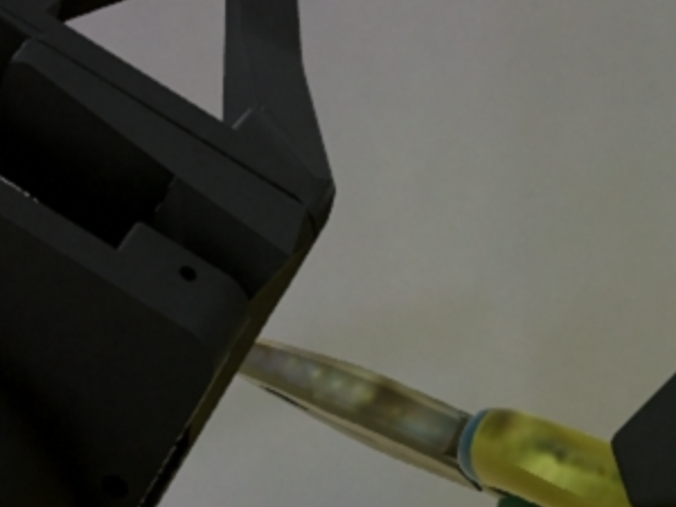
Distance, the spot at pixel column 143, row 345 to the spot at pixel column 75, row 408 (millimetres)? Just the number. 16
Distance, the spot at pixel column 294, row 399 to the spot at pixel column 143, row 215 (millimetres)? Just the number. 209
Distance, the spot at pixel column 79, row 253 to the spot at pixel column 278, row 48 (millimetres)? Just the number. 69
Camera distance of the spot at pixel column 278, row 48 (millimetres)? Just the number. 528
